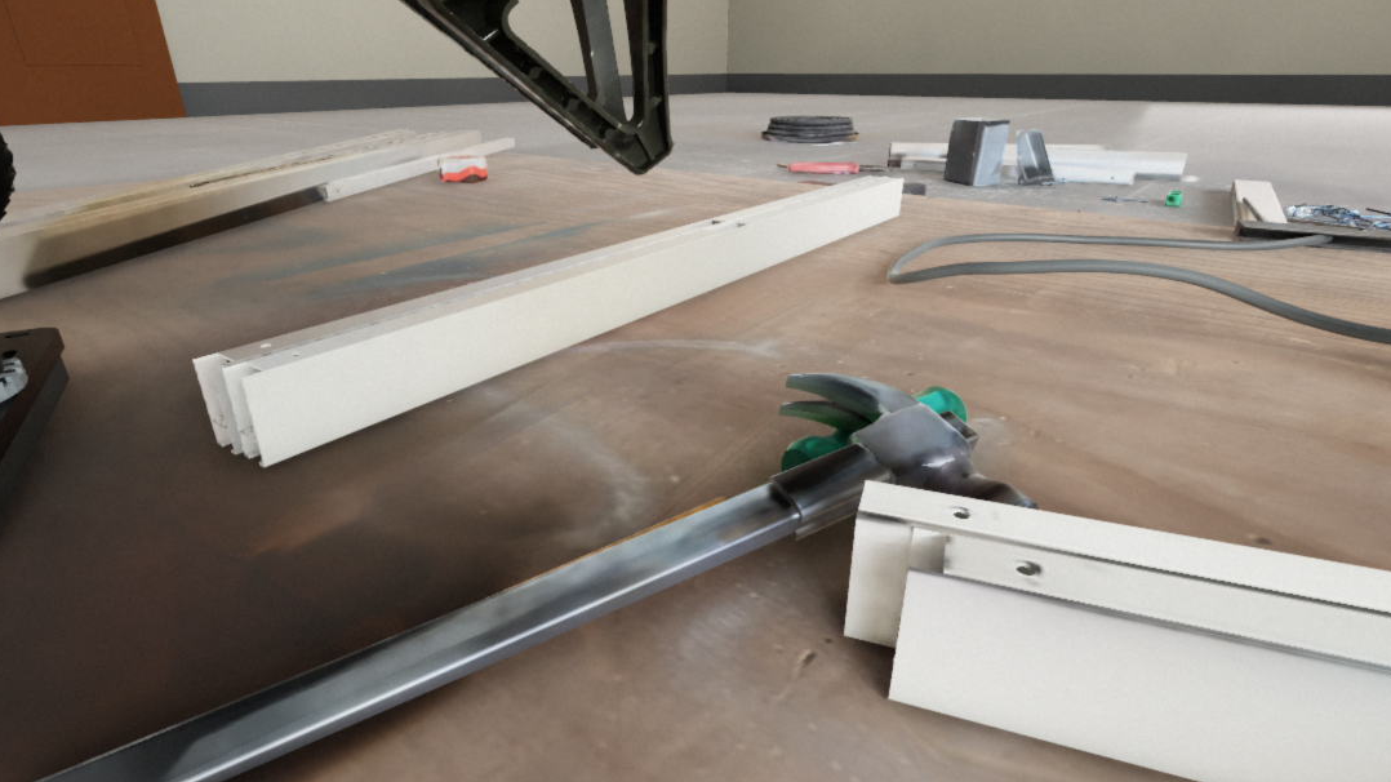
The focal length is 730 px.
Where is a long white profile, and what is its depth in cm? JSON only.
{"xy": [1363, 729], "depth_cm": 15.3}
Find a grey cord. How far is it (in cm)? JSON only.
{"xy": [1127, 266], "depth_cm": 43.3}
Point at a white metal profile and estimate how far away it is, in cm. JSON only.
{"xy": [884, 533], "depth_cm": 19.7}
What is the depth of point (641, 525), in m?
0.270
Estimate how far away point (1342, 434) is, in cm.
33.4
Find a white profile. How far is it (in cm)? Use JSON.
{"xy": [583, 306], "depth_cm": 44.2}
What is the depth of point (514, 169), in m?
1.216
